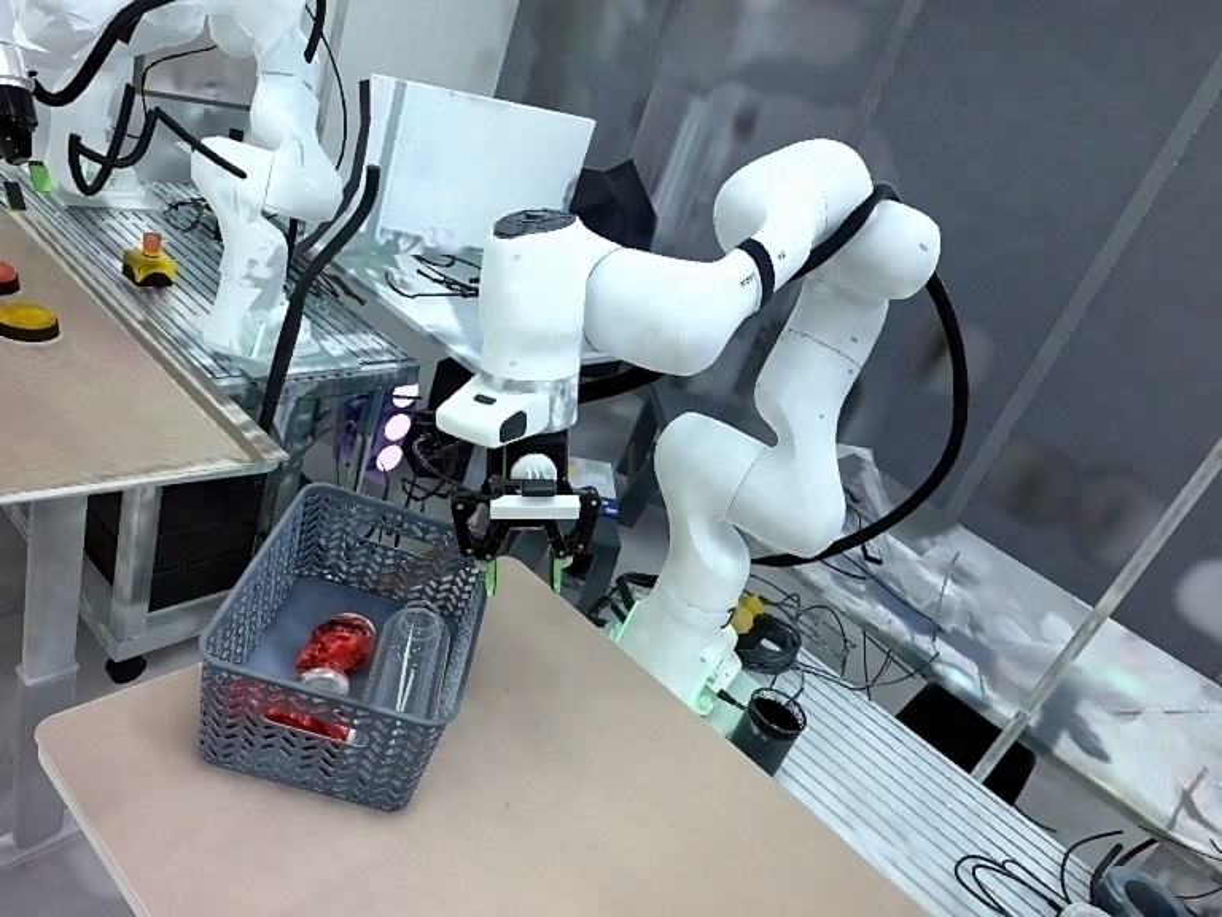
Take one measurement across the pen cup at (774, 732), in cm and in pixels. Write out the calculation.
Physical size ~ 7.7 cm
Opposite edges: (743, 712), (793, 744)
Size in the image = sqrt((793 - 743)**2 + (744 - 712)**2) = 59 px
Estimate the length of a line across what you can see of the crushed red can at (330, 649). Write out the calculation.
Physical size ~ 6.3 cm
Opposite edges: (310, 639), (362, 666)
Size in the image = sqrt((362 - 310)**2 + (666 - 639)**2) = 59 px
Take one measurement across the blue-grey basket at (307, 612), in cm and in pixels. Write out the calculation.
Physical size ~ 22.9 cm
Opposite edges: (218, 611), (467, 678)
Size in the image = sqrt((467 - 218)**2 + (678 - 611)**2) = 258 px
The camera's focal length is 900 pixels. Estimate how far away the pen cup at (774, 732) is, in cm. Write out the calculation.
Distance = focal length * physical size / size in the image = 900 * 7.7 / 59 = 117.5 cm
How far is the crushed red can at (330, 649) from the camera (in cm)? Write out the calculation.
Distance = focal length * physical size / size in the image = 900 * 6.3 / 59 = 96.1 cm
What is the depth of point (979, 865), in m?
1.224
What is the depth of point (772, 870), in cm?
91.8
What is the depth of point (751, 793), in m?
1.002
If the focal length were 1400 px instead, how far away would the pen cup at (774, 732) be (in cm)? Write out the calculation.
Distance = focal length * physical size / size in the image = 1400 * 7.7 / 59 = 182.7 cm
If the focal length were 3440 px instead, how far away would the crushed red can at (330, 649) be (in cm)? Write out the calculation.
Distance = focal length * physical size / size in the image = 3440 * 6.3 / 59 = 367.3 cm
